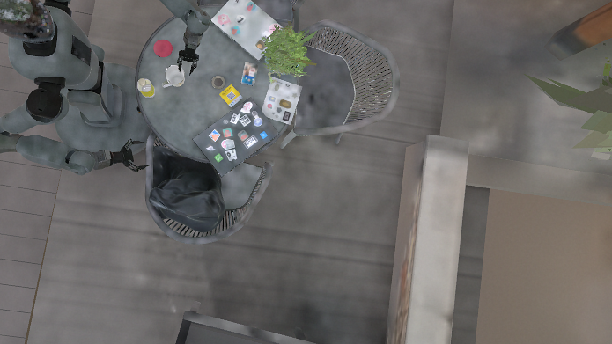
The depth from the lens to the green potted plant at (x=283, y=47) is 2.17 meters.
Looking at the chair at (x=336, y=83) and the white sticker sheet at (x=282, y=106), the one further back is the chair.
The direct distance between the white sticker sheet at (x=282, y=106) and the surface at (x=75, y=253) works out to 1.64 meters.
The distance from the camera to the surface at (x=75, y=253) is 2.80 meters.
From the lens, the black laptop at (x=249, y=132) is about 2.26 meters away.
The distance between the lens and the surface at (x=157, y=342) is 2.83 meters.
